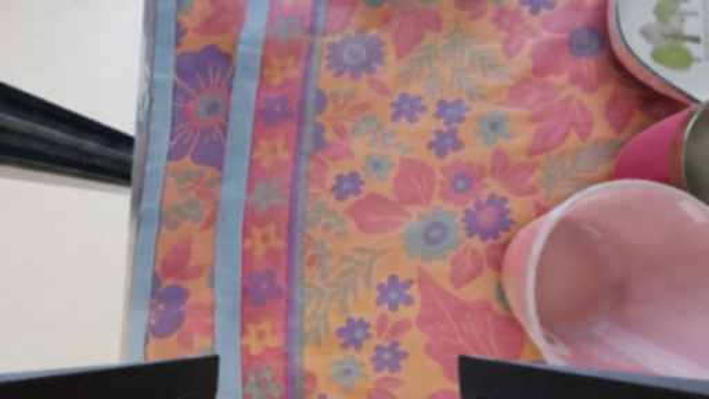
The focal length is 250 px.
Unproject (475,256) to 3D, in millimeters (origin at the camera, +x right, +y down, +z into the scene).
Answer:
(105, 50, 215)

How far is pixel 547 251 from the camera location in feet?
0.71

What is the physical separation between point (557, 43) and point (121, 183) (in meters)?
0.67

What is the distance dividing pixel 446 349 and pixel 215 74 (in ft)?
1.05

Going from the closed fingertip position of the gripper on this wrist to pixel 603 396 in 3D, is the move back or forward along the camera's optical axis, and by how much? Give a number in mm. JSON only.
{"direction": "back", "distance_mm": 52}

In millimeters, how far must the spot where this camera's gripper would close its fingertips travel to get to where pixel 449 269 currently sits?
149

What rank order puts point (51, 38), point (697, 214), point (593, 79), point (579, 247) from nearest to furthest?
1. point (697, 214)
2. point (579, 247)
3. point (593, 79)
4. point (51, 38)

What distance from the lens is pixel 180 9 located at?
0.787 ft

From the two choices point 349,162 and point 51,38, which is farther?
point 51,38

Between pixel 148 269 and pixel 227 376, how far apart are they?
110 millimetres

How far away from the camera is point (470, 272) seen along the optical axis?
0.702 feet

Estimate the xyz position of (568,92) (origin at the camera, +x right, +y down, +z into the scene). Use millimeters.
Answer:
(202, -101, 234)

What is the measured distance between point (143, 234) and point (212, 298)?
0.267ft

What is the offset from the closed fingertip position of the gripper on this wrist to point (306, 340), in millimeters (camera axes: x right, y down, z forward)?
(-33, 49, 109)

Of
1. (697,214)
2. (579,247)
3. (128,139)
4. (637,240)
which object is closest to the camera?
(697,214)

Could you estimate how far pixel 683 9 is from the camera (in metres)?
0.24

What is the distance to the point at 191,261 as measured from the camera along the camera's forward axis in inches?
8.41

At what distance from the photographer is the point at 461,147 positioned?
22.7 centimetres

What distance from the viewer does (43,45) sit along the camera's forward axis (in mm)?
1021

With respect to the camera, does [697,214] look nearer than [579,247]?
Yes

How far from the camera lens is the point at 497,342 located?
0.21 metres

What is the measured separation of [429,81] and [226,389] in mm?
320

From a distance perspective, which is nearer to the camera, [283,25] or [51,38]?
[283,25]

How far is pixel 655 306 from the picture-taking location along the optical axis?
0.613 ft

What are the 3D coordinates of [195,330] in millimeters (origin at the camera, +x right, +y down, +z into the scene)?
(-133, 110, 209)

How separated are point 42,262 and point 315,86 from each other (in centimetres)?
137.6

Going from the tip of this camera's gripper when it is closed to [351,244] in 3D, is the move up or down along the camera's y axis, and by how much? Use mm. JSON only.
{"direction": "up", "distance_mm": 26}
